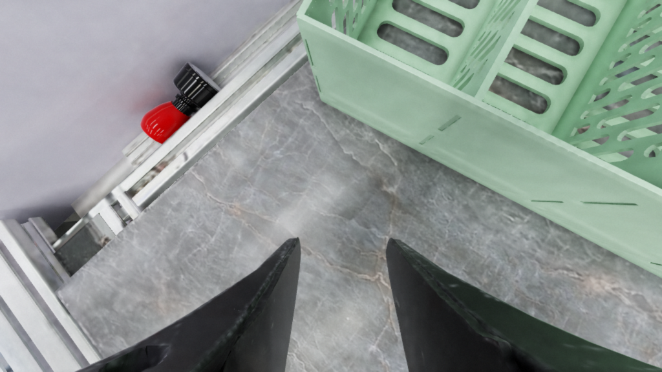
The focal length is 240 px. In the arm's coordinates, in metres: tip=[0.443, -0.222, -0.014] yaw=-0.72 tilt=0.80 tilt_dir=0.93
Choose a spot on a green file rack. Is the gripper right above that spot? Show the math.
Green file rack: pixel (623, 205)
Going straight down, the gripper lands at: (346, 216)
Gap right in the picture ≈ 0.123 m
Gap up in the picture ≈ 0.013 m
Picture right, in the arm's axes = (cos(yaw), sin(yaw)) = (cos(-0.72), sin(-0.72)) = (0.752, -0.659)
Picture up, in the arm's axes = (-sin(yaw), cos(yaw)) = (0.659, 0.752)
Move = gap right × picture right + gap up × picture up = 0.123 × (0.752, -0.659) + 0.013 × (0.659, 0.752) = (0.101, -0.071) m
Goal = tip + move = (0.443, -0.222) + (0.101, -0.071) = (0.544, -0.293) m
Length of the move = √(0.101² + (-0.071)²) = 0.123 m
Lined up (within 0.02 m)? 0.123 ≥ 0.02, so no
